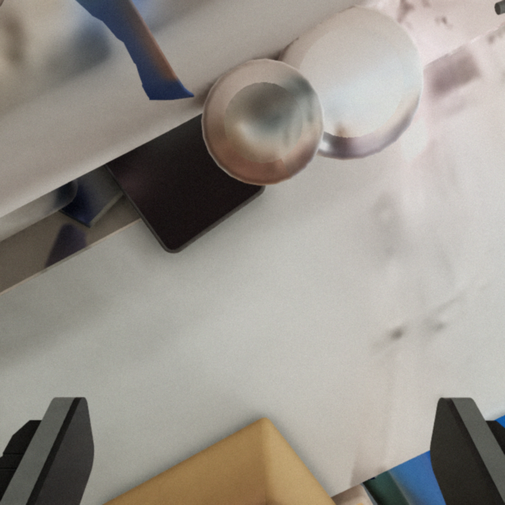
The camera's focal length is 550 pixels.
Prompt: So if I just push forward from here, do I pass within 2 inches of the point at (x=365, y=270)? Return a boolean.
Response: False

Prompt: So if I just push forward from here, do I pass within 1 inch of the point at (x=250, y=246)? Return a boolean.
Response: False

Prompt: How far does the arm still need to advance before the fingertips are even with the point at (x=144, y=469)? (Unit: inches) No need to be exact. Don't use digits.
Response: Seven inches.

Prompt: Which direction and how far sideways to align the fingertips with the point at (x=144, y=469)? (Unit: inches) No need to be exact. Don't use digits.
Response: Three inches left.

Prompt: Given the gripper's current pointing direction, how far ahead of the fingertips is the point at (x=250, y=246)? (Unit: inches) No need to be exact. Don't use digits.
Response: Nine inches.

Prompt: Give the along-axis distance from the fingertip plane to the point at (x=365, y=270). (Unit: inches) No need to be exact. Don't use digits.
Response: Nine inches.

